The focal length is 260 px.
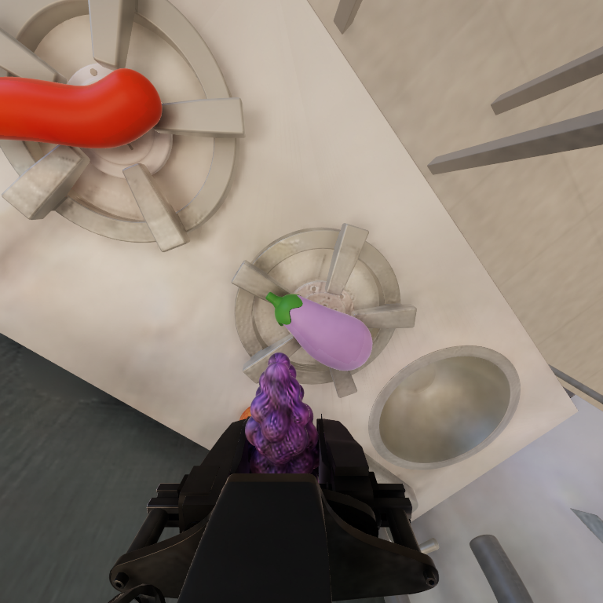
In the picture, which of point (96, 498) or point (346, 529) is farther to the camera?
point (96, 498)

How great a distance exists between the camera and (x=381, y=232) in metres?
0.191

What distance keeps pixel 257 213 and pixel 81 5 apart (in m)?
0.127

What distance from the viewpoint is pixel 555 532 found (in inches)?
9.57

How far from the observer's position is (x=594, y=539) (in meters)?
0.226

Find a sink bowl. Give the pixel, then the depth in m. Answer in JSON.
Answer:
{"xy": [431, 399], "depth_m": 0.326}

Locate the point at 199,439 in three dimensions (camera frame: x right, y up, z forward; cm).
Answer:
(-9.7, -13.1, 24.3)

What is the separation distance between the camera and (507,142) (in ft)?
1.416

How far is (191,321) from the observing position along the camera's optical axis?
0.200 meters

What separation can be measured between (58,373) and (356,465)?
303 millimetres

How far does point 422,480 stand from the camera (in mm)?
301

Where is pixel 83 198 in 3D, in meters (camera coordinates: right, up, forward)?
(-0.138, 0.065, 0.162)

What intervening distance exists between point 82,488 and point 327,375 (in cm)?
21.3

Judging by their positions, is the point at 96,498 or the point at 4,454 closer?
the point at 4,454

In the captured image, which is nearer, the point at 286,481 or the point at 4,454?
the point at 286,481

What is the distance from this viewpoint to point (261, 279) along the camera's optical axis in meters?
0.167

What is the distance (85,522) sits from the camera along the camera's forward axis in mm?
189

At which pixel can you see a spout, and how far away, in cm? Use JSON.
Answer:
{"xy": [511, 593], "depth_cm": 15.5}

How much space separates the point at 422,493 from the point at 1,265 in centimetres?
45.5
